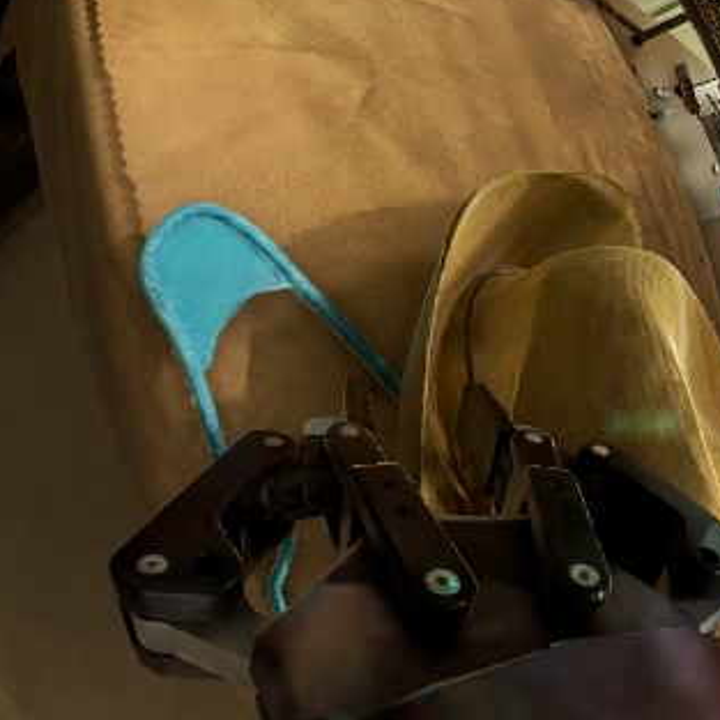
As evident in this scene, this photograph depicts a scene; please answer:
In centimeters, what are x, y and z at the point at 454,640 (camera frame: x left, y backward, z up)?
(-1.5, -6.8, -4.2)

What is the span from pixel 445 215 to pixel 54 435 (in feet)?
2.67

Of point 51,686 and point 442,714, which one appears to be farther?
point 51,686

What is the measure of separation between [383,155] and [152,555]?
0.23m

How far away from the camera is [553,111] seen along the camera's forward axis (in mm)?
365

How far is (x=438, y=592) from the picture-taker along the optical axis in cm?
7.0

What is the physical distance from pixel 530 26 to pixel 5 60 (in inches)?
19.96

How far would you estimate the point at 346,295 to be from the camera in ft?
0.76

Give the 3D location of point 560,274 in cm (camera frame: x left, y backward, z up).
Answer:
(-8.6, -20.8, 3.8)

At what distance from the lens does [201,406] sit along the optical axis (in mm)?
168

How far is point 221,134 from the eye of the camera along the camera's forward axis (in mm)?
211

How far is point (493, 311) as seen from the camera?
0.774 ft

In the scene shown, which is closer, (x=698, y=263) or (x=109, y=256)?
(x=109, y=256)

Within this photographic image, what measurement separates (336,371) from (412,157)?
13.1cm

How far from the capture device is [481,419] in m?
0.15

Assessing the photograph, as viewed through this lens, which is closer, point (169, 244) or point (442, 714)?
point (442, 714)

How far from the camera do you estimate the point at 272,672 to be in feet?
0.21

